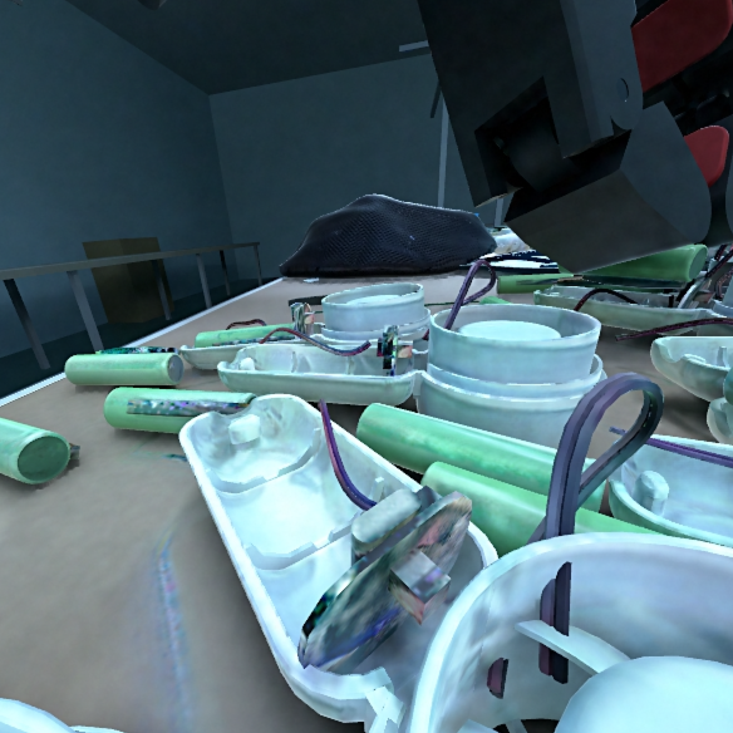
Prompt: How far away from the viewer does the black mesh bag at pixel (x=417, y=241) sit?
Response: Approximately 16 in.

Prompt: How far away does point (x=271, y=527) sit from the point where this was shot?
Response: 2 in or so.

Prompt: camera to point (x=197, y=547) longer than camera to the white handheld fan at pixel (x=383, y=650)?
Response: yes

